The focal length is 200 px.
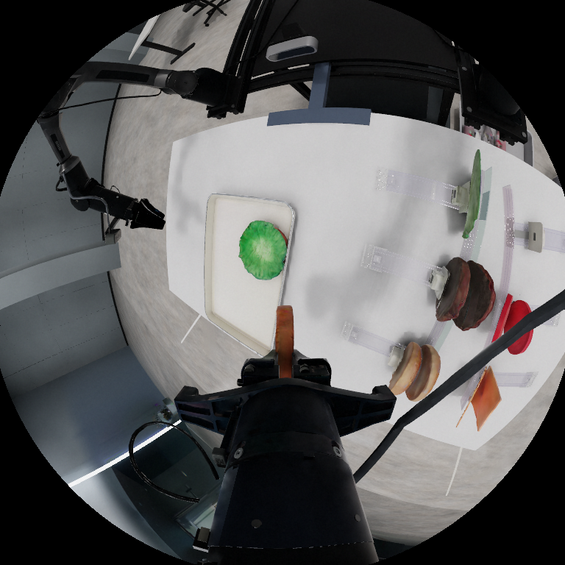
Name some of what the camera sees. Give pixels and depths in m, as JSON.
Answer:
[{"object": "dark brown meat patty", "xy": [455, 290], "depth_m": 0.174}, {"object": "clear rack", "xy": [508, 254], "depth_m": 0.157}, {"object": "green lettuce", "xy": [266, 254], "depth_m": 0.393}]

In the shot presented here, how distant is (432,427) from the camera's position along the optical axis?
0.290 m

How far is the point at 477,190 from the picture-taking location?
0.122 metres

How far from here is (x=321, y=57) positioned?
0.239 metres

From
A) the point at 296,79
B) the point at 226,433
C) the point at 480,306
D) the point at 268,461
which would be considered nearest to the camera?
the point at 268,461

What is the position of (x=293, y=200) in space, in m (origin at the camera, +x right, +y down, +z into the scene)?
(0.021, -0.152, 0.356)

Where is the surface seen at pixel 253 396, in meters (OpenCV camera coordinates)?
(-0.016, 0.064, 0.100)

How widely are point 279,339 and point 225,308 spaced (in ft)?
1.343

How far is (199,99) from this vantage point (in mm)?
316

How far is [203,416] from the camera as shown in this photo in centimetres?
10.3

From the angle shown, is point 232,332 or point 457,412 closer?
point 457,412

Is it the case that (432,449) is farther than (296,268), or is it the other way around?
(432,449)

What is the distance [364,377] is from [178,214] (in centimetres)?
70.3

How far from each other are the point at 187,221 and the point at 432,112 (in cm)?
100.0

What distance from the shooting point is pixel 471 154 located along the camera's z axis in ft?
0.536

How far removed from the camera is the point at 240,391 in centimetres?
10.3

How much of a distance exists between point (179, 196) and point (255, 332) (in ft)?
1.605

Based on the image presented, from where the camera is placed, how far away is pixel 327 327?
38.9 centimetres
